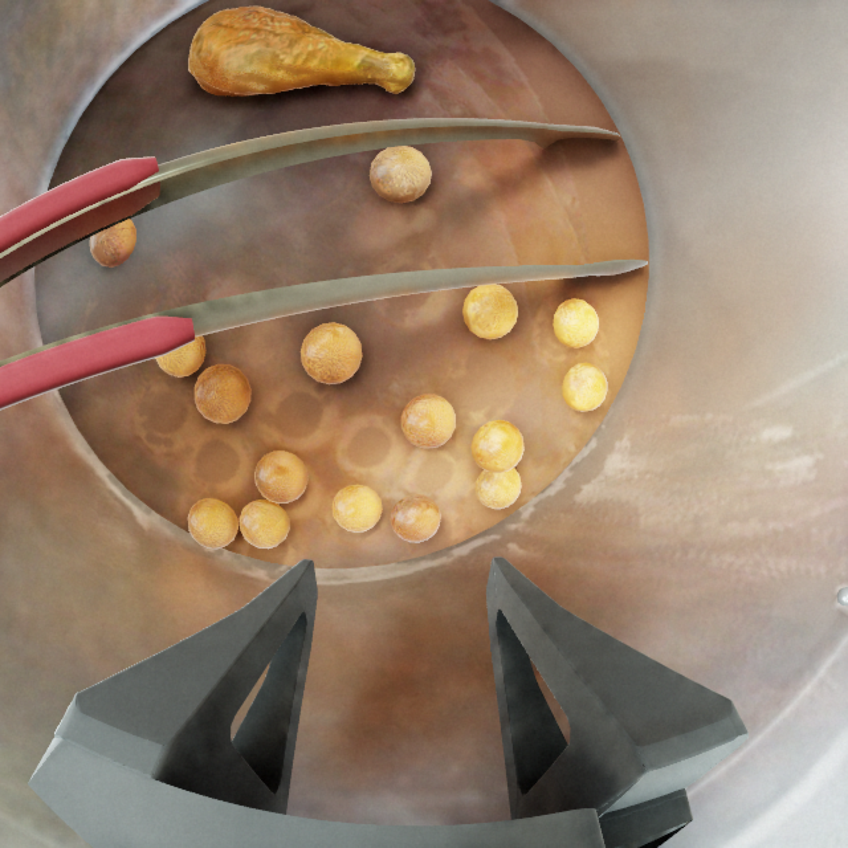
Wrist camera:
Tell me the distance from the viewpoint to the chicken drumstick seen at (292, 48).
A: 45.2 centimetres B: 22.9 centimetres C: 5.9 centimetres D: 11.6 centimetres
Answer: D
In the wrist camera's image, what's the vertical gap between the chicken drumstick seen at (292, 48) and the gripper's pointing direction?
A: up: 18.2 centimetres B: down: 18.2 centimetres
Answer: A
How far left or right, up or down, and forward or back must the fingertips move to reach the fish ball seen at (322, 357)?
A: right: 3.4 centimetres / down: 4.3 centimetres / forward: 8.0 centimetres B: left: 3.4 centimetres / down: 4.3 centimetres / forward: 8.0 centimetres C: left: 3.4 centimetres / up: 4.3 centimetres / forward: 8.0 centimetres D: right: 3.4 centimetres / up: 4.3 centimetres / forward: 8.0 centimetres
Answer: C
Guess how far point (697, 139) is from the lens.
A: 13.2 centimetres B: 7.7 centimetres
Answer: A
